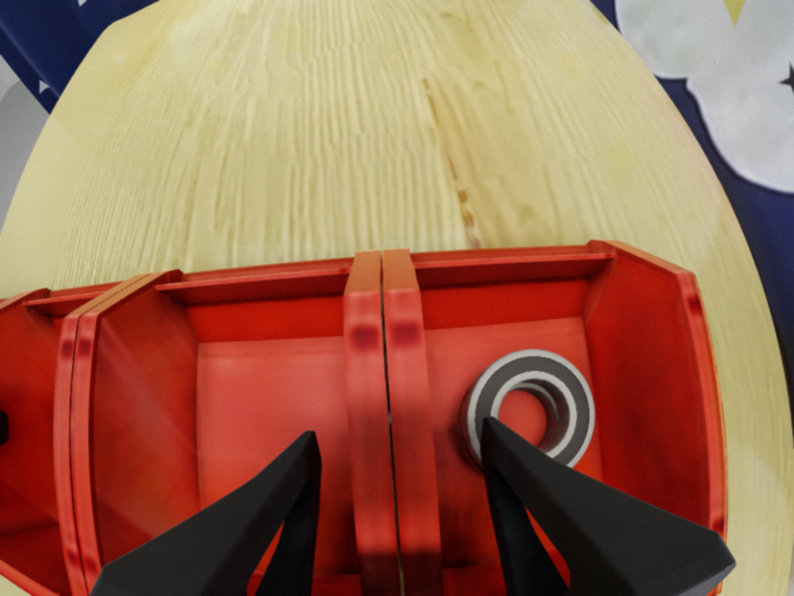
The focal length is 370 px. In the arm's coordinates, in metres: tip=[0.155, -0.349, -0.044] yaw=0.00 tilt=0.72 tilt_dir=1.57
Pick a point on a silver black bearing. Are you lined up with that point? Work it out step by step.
Silver black bearing: at (536, 371)
Where the gripper would land, going straight down: (399, 434)
Gap right in the picture ≈ 0.056 m
Gap up in the picture ≈ 0.021 m
Picture right, in the arm's axes = (cos(yaw), sin(yaw)) = (cos(0.00), sin(0.00)) = (1.000, 0.000)
Picture up, in the arm's axes = (-sin(yaw), cos(yaw)) = (0.000, 1.000)
Move = gap right × picture right + gap up × picture up = 0.056 × (1.000, 0.000) + 0.021 × (0.000, 1.000) = (0.056, 0.021) m
Goal = tip + move = (0.155, -0.349) + (0.056, 0.021) = (0.211, -0.328) m
Length of the move = √(0.056² + 0.021²) = 0.060 m
Lined up (within 0.02 m)? 0.060 ≥ 0.02, so no
